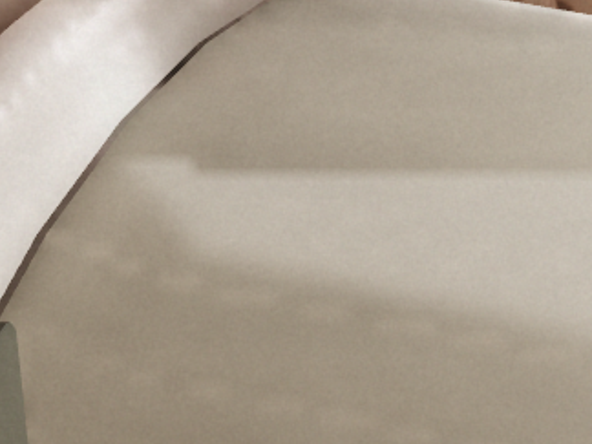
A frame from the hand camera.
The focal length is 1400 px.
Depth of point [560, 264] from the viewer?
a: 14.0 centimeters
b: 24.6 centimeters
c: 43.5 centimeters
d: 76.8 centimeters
b
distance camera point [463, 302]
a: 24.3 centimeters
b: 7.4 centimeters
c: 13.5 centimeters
a
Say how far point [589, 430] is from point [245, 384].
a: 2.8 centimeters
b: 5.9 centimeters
b
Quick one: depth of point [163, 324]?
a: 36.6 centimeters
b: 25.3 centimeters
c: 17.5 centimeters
b
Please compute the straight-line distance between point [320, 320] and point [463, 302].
2.5 centimeters
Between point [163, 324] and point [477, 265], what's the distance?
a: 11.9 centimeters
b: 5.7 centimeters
b
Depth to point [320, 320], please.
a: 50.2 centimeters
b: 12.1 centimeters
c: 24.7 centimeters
c
